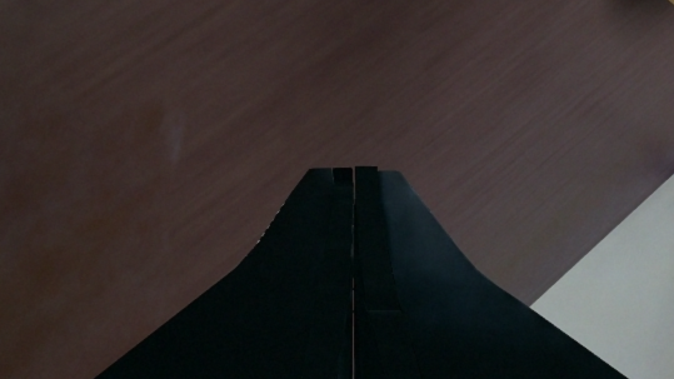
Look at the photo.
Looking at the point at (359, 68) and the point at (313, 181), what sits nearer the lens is the point at (313, 181).
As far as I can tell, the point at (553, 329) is 3 inches from the camera.
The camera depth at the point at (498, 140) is 17 inches.
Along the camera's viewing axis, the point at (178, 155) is 12 inches out.
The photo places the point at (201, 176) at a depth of 12 inches.
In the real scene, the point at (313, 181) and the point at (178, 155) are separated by 7 inches, point to point.
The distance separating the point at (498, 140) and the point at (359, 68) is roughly 4 inches.
